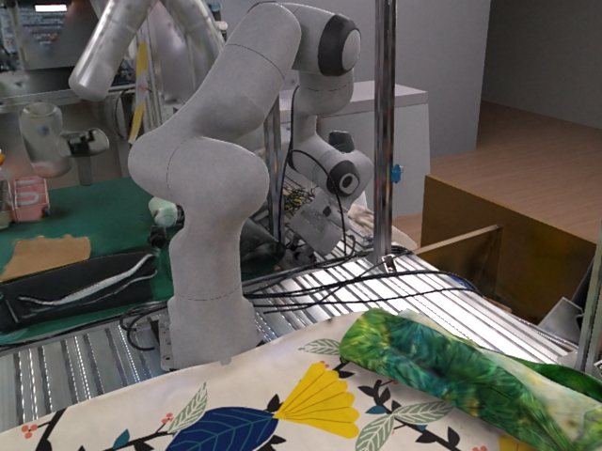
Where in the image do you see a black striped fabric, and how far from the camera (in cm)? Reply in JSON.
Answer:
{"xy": [70, 301], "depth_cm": 124.1}

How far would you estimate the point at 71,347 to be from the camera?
1031 millimetres

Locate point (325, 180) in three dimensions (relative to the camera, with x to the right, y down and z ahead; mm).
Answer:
(57, -101, 1280)

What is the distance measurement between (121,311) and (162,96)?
1.921 m

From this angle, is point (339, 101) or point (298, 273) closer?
point (339, 101)

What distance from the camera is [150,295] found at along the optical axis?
1264 mm

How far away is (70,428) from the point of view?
0.833m

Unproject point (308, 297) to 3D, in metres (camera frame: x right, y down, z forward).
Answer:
(0.015, 0.149, 1.167)

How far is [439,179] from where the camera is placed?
192.3 centimetres

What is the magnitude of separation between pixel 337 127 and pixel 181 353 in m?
2.318

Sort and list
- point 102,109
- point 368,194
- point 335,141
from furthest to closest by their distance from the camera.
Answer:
1. point 368,194
2. point 102,109
3. point 335,141

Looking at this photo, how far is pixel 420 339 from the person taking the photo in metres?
0.930

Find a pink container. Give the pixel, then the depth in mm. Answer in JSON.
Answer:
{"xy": [36, 187], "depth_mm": 1726}

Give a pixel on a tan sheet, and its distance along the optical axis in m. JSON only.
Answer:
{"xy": [45, 247], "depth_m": 1.496}

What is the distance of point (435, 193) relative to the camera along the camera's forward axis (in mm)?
1949

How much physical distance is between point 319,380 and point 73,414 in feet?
1.250

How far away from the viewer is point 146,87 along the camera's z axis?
2.826m

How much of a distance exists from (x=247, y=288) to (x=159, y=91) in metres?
1.967

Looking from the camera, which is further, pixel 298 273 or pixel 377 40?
pixel 298 273

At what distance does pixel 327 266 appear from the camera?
127.6 centimetres
